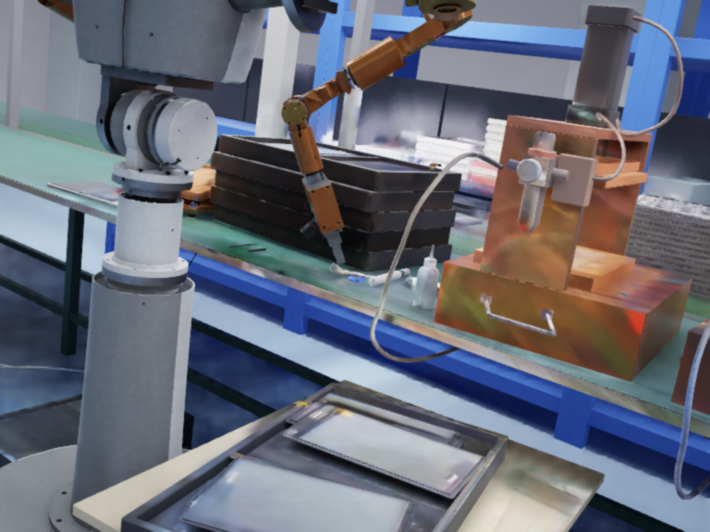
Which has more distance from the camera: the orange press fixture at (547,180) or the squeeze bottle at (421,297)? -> the squeeze bottle
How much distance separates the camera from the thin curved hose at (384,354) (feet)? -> 4.5 ft
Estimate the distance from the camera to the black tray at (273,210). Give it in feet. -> 5.7 ft
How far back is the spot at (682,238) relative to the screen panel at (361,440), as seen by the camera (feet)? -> 2.2 ft
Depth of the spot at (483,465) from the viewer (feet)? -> 3.8 ft
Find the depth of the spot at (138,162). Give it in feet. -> 3.9 ft
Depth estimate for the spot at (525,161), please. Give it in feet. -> 3.7 ft
